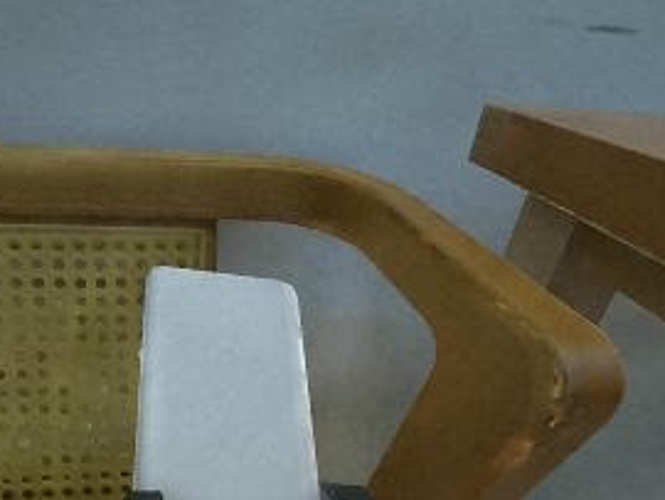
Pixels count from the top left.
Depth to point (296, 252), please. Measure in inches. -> 19.8 inches
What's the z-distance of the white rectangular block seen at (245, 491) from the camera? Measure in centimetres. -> 18.7 centimetres
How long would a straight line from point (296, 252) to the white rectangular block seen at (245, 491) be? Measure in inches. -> 12.7 inches
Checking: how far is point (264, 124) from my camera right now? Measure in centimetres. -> 45.5 centimetres
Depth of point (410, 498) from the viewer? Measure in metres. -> 0.323 metres
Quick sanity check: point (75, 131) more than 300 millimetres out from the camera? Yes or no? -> yes
